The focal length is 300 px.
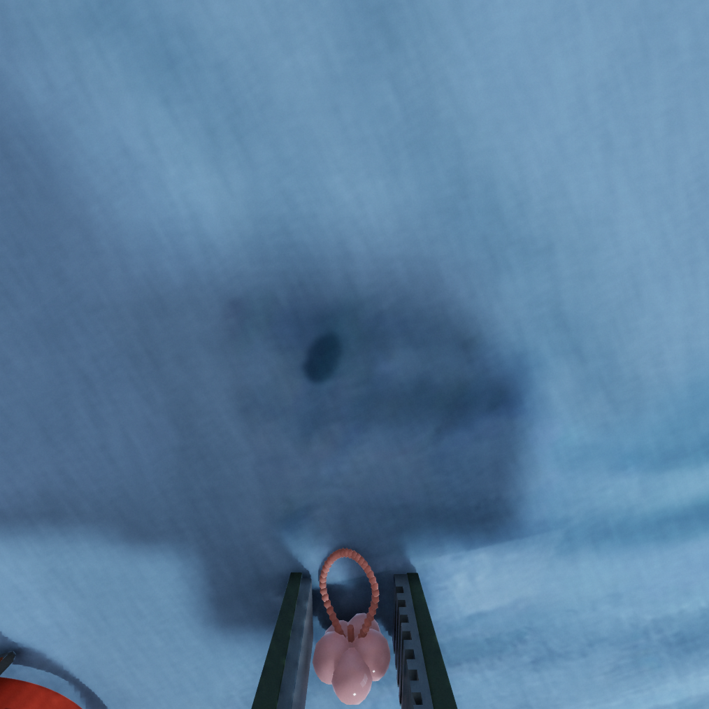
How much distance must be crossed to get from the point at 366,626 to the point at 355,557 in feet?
0.059

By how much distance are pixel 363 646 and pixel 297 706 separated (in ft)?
0.068

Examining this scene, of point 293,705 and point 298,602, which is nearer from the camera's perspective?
point 293,705

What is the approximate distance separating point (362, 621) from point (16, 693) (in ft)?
0.353

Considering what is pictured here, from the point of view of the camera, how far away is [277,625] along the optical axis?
64 mm

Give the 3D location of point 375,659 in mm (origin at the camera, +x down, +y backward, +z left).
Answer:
(93, -65, -5)

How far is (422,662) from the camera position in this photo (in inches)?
2.20

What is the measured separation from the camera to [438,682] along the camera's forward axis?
5.2cm

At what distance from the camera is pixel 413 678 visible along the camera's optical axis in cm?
5.4

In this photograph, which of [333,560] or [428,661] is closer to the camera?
[428,661]

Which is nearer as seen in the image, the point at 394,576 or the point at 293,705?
the point at 293,705

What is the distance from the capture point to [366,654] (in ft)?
0.215

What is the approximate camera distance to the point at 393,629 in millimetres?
77

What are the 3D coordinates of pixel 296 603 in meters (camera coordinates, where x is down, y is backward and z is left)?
(0.081, -0.070, 0.016)

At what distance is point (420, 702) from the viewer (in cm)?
5.0

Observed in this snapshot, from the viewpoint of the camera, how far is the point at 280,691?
0.167 ft
